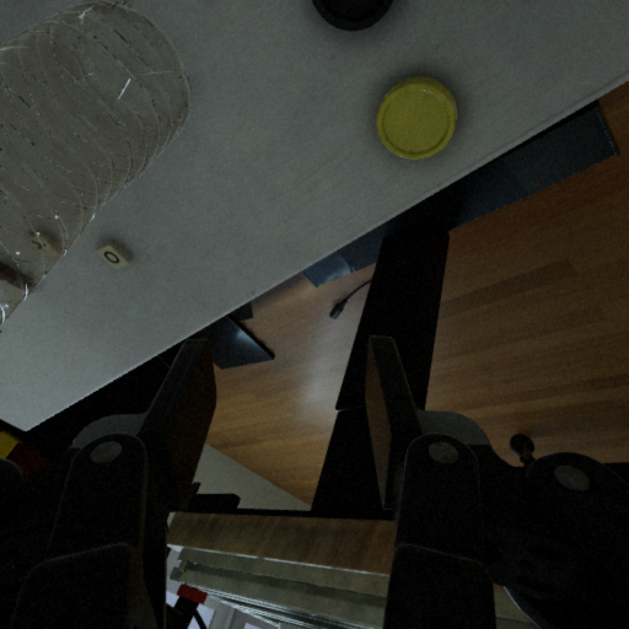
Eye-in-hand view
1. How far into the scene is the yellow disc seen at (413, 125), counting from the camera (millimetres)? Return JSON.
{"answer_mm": 181}
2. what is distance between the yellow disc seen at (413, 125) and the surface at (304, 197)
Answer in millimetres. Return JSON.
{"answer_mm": 71}
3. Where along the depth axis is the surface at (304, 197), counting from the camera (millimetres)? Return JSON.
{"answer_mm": 232}
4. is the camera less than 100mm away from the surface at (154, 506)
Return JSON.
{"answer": true}
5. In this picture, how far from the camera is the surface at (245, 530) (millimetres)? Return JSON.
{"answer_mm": 518}
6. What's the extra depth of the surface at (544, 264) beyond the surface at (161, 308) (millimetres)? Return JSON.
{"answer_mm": 628}
